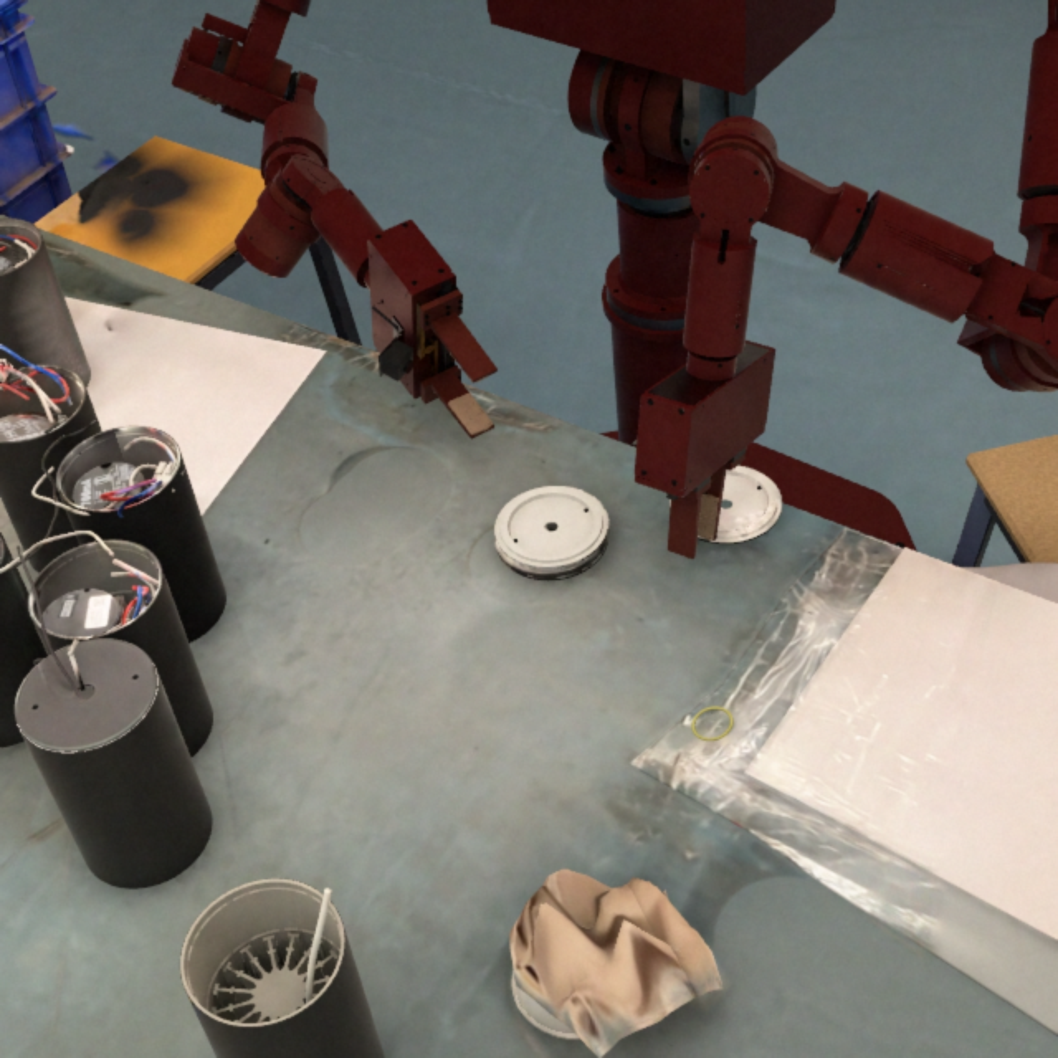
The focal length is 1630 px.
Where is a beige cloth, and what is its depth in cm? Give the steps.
Position in the image: (604, 981)
Endpoints: (558, 871), (646, 1026)
Span in pixels = √((646 − 558)² + (1026 − 871)²) = 178 px
True span ≈ 11.4 cm
Depth = focal length × true span / span in pixels = 1630 × 11.4 / 178 = 104.4 cm
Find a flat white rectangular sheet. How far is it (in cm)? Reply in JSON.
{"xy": [865, 777], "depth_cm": 116.2}
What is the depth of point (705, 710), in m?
1.220
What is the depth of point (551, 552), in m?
1.329
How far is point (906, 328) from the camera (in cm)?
279.6
